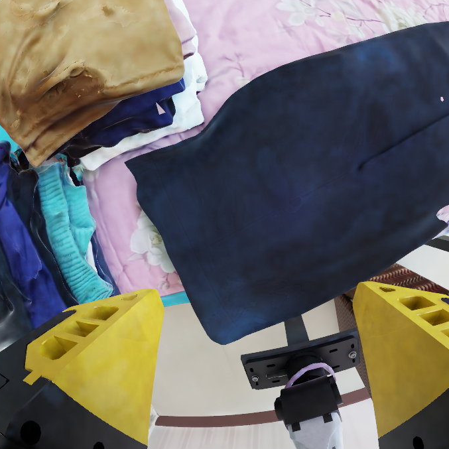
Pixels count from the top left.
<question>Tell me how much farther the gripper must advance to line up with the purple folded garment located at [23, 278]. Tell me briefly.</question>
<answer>6.8 centimeters forward.</answer>
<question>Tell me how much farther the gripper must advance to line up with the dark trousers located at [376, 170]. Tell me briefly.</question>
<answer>25.7 centimeters forward.</answer>
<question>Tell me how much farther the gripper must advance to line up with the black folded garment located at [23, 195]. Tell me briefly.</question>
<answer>12.4 centimeters forward.</answer>
